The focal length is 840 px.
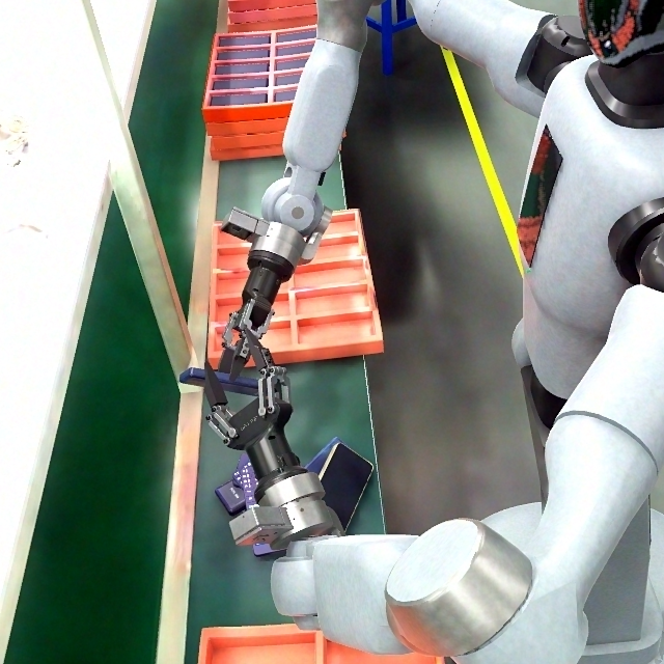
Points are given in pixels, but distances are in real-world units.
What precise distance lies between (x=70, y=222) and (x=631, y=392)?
0.694m

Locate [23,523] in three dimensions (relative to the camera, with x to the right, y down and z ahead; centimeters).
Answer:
(-27.3, 16.9, 73.9)

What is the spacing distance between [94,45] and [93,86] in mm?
55

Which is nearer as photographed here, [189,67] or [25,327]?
[25,327]

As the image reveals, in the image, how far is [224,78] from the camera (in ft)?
6.528

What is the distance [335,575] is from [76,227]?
0.529 m

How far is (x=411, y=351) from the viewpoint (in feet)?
8.228

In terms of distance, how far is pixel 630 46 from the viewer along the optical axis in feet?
2.499

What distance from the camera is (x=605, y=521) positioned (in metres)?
0.593

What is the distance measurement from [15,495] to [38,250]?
1.171ft

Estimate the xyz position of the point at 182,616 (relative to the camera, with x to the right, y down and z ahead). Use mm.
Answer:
(-205, 390, 1143)

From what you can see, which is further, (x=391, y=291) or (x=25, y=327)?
(x=391, y=291)

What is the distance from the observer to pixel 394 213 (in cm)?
301.3

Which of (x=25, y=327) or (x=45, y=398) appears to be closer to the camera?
(x=45, y=398)

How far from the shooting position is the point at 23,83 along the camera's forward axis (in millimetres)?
1305

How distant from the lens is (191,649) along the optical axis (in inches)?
43.83

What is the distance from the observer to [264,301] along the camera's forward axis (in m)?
1.181
